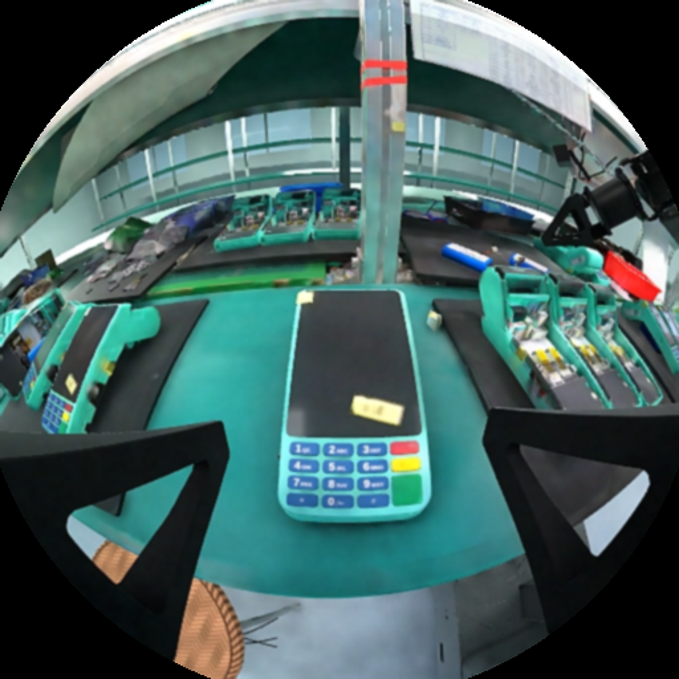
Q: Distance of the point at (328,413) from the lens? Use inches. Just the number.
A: 4.8
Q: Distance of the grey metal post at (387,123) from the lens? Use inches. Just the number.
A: 7.0
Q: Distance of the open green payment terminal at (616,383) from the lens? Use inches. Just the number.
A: 5.2
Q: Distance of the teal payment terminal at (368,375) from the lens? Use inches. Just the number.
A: 5.3
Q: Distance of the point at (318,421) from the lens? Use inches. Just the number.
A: 4.7
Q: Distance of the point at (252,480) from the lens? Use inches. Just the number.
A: 5.0
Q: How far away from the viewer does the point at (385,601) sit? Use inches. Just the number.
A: 18.3
